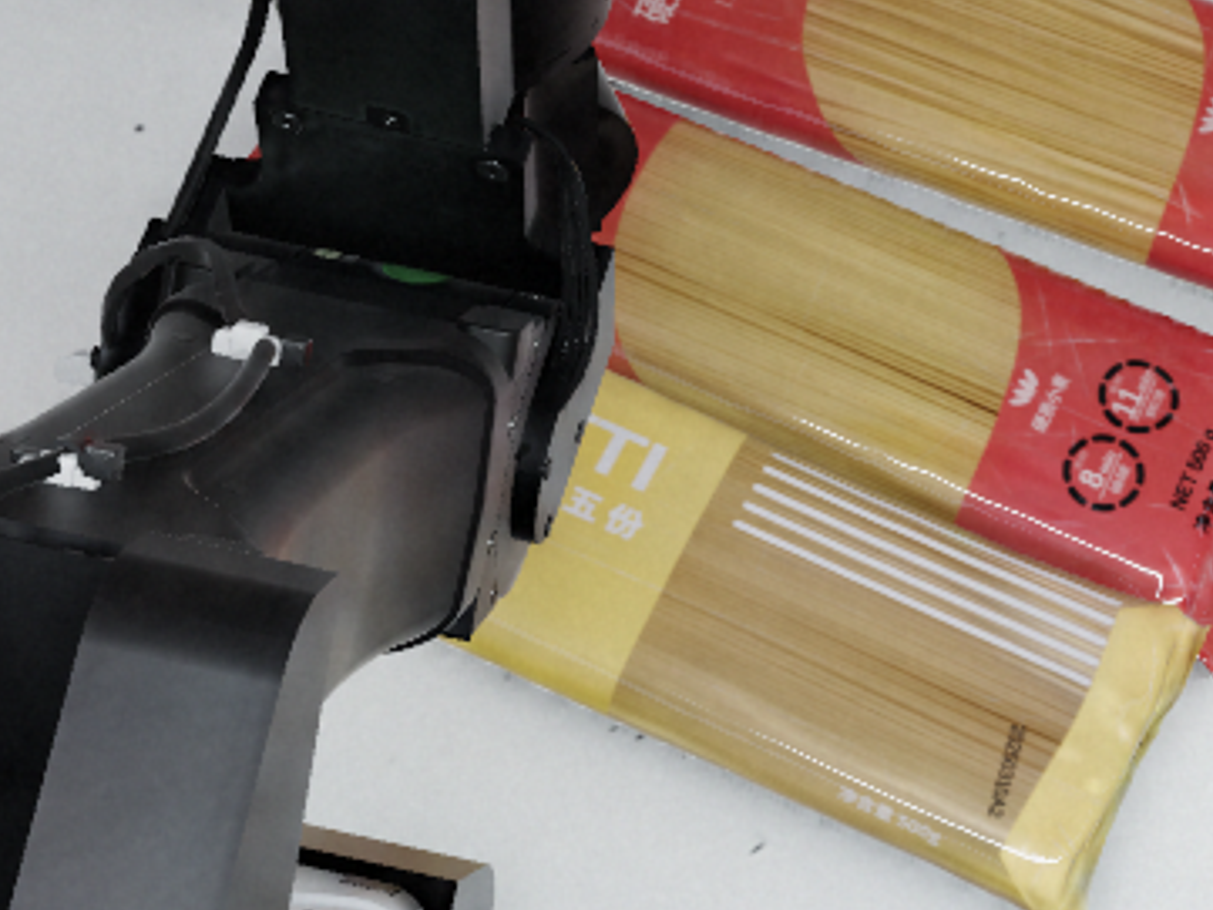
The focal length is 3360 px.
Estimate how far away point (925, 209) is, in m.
0.914
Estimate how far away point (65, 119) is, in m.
0.922
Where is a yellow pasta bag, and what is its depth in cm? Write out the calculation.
Location: (754, 639)
Edge pixels: (759, 788), (895, 497)
Size in pixels = √((895 − 759)² + (788 − 497)²) = 321 px
Physical size ≈ 8.3 cm
Distance from the camera = focal length × physical size / size in pixels = 3360 × 8.3 / 321 = 86.9 cm
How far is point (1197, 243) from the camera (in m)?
0.886
